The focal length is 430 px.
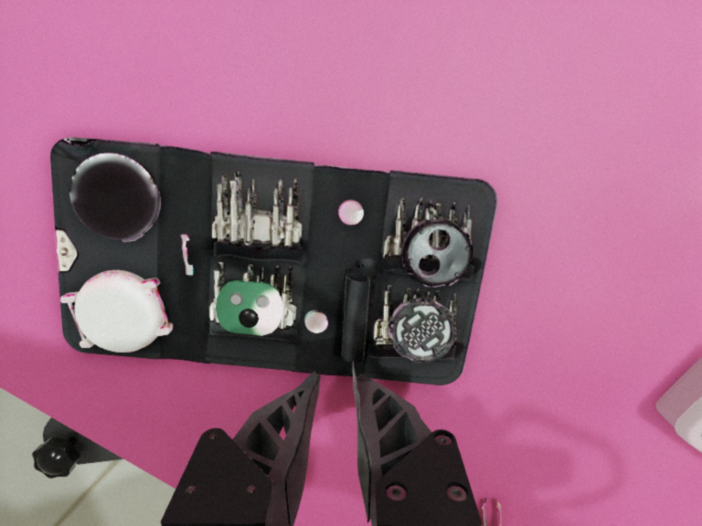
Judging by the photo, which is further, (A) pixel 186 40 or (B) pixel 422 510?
(A) pixel 186 40

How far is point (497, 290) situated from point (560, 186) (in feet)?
0.189

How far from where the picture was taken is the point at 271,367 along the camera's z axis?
0.734ft

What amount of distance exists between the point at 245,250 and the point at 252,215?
1.7cm

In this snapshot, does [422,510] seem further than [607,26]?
No

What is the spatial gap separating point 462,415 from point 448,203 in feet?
0.390

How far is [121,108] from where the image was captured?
19.2 centimetres

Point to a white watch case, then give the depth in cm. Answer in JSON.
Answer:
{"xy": [110, 320], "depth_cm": 20.6}

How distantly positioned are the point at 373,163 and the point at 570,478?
214 mm

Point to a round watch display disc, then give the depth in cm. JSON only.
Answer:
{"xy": [409, 333], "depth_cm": 21.1}

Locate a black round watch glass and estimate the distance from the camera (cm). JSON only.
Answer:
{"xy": [104, 191], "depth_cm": 19.5}

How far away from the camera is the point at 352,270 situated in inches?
8.28

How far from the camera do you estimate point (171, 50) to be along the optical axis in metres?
0.185

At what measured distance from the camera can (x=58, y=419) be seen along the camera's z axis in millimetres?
236

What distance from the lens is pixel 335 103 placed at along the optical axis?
19.2cm

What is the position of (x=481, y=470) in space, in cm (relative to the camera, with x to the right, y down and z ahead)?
(7.5, 12.0, 24.7)

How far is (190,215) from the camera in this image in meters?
0.203

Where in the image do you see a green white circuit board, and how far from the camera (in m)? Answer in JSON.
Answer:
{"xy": [241, 303], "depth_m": 0.205}

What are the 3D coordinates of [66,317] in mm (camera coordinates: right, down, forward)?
(-143, 27, 215)

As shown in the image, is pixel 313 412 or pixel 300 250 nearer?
pixel 313 412

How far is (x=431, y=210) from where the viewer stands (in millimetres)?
203
